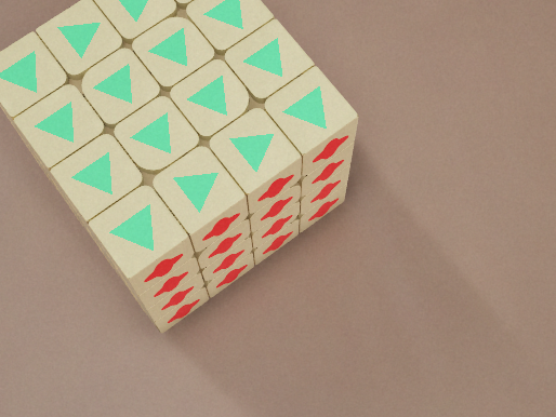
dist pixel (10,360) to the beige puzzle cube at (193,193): 82 mm
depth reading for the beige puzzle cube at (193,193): 208 mm
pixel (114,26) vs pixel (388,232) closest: pixel (114,26)
